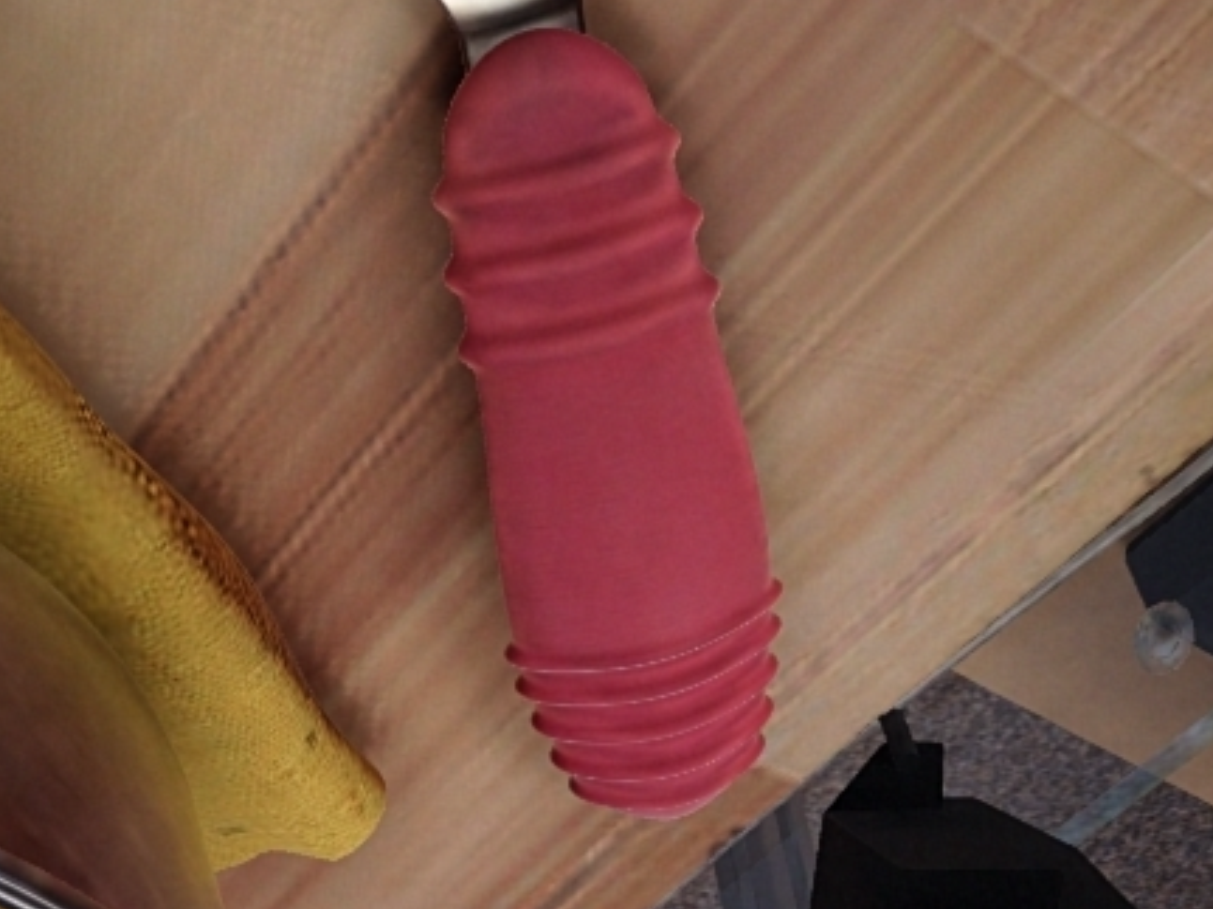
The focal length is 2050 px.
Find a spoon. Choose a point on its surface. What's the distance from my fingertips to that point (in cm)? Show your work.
Where the fingertips would meet: at (373, 888), depth ≈ 10.4 cm
Spoon: at (645, 378), depth ≈ 15.0 cm
Forward = object depth - fingertip depth = 15.0 - 10.4 = 4.6 cm
Right of the fingertips ≈ 2.0 cm
Down from the fingertips ≈ -3.0 cm
Distance = sqrt(forward^2 + right^2 + down^2) = sqrt(4.6^2 + 2.0^2 + (-3.0)^2) = 5.8 cm
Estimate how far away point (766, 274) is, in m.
0.16
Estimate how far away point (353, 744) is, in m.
0.19
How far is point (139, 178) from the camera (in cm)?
15.4
